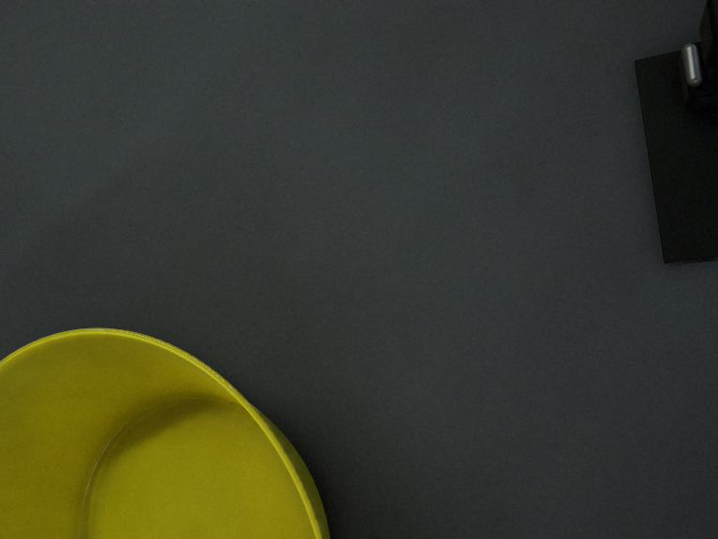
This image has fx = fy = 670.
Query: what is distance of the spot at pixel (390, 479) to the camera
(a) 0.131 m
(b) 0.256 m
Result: (b)
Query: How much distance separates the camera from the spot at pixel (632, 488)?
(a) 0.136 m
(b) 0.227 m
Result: (b)
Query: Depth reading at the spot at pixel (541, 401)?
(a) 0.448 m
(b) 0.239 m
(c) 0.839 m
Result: (b)
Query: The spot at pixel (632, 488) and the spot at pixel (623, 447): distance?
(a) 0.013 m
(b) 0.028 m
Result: (a)
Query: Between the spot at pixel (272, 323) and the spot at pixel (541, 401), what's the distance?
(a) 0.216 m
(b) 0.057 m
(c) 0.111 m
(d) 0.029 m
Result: (c)
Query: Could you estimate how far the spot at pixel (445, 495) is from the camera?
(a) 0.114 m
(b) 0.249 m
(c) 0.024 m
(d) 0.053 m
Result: (b)
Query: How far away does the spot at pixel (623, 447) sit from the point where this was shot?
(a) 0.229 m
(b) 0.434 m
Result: (a)
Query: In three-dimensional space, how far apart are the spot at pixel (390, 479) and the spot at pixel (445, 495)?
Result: 0.022 m.
